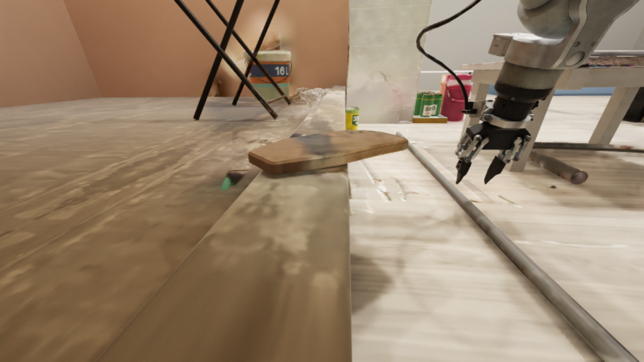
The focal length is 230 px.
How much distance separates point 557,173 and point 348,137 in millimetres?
653

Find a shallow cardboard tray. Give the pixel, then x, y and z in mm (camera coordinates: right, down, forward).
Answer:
[426, 120], at (572, -333, 1250)

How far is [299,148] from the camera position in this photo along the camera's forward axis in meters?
0.259

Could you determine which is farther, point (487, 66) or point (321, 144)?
point (487, 66)

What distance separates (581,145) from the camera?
0.773m

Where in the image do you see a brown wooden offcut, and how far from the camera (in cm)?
(290, 149), 25.5 cm

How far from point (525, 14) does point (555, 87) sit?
35.3 cm

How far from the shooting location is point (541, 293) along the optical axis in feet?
0.944

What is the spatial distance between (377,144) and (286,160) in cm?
11.4

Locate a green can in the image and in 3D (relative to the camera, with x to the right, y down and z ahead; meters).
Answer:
(426, 97), at (0.559, -0.445, 1.215)

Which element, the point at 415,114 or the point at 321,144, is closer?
the point at 321,144

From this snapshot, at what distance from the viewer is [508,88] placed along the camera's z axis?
326mm

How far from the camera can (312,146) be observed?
0.265m

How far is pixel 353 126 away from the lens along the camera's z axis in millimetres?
922

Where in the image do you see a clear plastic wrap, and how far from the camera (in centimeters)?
(302, 94), 116.3 centimeters

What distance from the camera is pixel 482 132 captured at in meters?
0.378

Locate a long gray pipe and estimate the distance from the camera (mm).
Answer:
(553,294), 272 mm

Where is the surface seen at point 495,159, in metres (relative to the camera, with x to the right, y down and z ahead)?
(0.328, -0.040, 0.430)

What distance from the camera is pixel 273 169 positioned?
0.732 ft

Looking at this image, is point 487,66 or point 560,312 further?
point 487,66

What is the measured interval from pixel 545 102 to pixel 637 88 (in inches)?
21.86

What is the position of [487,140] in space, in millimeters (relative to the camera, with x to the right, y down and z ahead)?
(276, -68, 380)
